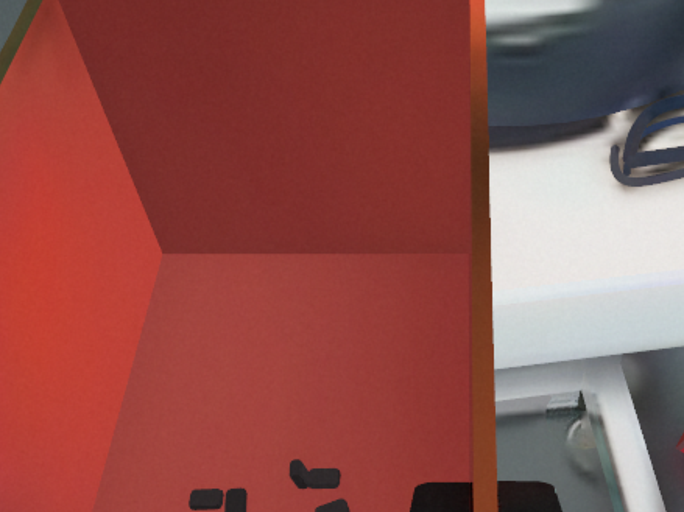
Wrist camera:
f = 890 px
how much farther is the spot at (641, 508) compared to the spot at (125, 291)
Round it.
23in.

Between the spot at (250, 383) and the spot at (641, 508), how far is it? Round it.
28in.

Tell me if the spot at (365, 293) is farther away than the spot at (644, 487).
No.

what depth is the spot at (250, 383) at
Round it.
9in.

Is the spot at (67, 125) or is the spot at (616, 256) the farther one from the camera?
The spot at (616, 256).

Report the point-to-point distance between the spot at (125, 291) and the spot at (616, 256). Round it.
6in.

